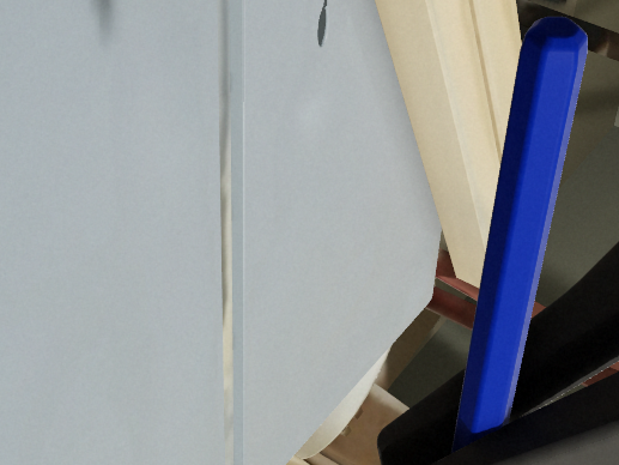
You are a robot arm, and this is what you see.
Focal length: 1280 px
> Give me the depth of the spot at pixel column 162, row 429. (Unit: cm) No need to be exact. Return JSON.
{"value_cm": 48}
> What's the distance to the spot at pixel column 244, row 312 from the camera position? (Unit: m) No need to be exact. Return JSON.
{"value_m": 0.49}
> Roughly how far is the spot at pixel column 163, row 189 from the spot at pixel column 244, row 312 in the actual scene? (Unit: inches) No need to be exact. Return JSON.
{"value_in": 4}
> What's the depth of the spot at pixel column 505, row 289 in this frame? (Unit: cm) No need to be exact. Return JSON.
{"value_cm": 15}
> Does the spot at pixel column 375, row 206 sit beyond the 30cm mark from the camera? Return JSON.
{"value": true}
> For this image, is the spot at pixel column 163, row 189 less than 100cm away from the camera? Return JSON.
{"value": true}
